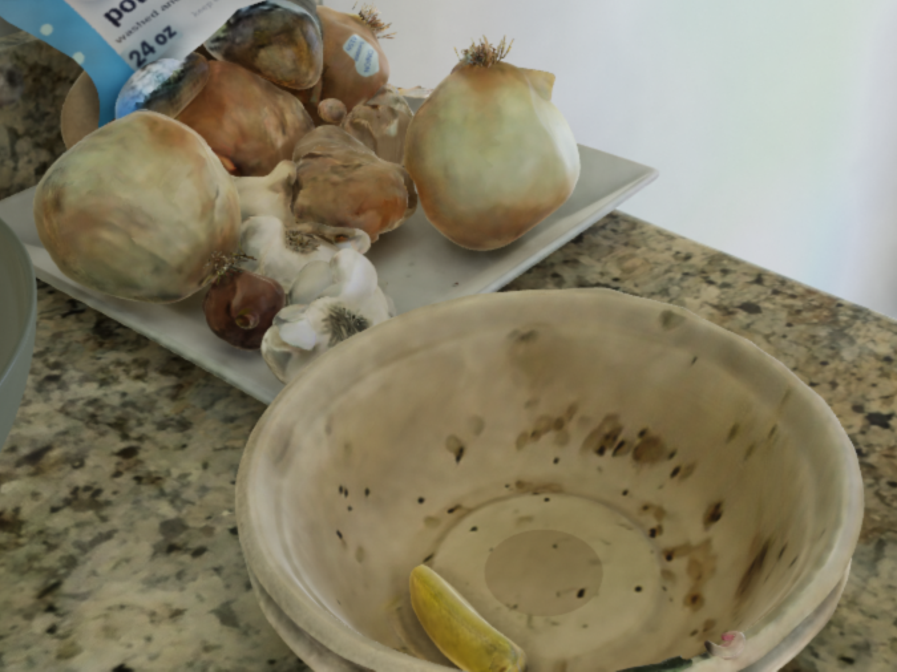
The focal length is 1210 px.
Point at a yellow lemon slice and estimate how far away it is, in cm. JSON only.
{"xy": [444, 618], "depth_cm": 40.2}
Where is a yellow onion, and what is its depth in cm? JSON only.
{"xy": [173, 229], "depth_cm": 54.6}
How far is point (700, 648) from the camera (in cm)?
40.2
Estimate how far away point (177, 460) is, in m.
0.516
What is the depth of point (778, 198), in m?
1.501
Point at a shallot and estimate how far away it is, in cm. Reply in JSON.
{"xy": [246, 323], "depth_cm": 52.1}
